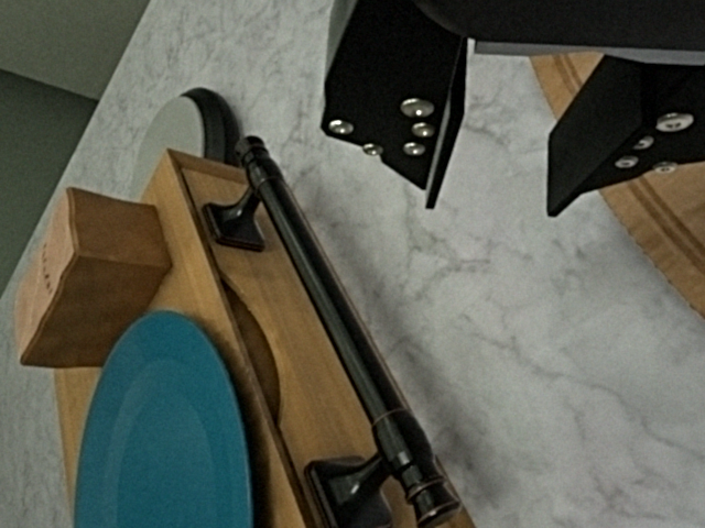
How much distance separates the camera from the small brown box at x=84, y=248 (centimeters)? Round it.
40
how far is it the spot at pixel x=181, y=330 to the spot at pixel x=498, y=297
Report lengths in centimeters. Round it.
21
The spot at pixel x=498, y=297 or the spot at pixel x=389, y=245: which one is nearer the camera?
spot at pixel x=498, y=297
